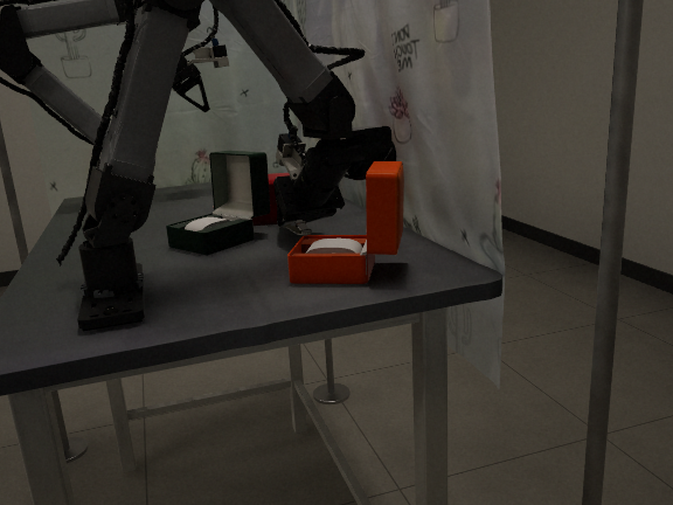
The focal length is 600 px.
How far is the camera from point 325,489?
4.922 ft

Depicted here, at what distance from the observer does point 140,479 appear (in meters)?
1.57

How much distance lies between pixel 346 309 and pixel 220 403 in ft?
4.50

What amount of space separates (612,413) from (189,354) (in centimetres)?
152.4

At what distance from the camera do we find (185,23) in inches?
27.08

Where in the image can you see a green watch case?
(248, 188)

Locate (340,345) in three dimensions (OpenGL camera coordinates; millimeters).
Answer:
(15, -354, -2286)

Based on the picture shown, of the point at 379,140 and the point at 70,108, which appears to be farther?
the point at 70,108

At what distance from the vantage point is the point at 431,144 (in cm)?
83.8

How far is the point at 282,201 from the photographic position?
2.958 ft

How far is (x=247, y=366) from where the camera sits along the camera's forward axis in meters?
2.16

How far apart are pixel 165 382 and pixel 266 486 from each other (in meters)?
0.71

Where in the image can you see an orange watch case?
(360,265)

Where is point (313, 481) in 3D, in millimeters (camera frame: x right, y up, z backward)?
(-58, -584, -1533)

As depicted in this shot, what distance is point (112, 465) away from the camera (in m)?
1.64

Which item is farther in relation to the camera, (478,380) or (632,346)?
(632,346)

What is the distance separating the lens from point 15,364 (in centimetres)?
58.3

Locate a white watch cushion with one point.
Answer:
(335, 244)

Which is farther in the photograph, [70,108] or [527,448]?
[527,448]

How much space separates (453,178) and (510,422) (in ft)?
3.80
